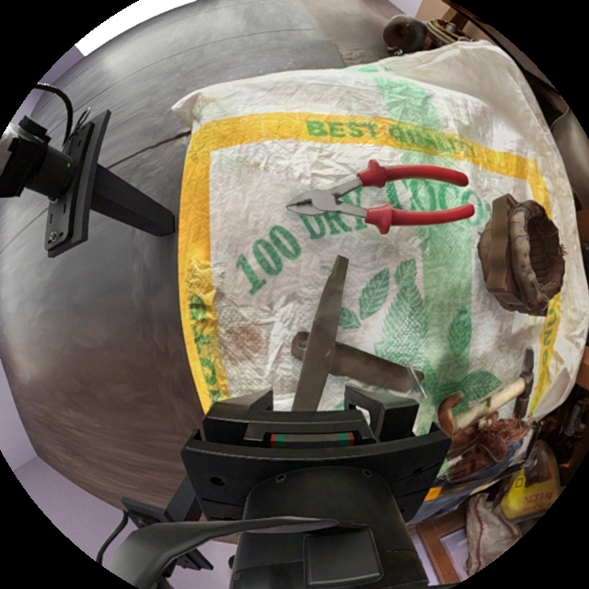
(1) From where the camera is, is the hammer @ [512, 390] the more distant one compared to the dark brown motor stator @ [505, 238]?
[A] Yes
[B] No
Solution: A
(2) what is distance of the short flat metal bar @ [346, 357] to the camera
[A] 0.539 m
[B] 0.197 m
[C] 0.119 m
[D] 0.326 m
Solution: B
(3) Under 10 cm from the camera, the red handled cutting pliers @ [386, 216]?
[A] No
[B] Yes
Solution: A
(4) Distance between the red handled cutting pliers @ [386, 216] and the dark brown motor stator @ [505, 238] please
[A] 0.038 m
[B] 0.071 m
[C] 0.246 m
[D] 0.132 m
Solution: D
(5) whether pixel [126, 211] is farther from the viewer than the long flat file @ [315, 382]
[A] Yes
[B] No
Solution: A
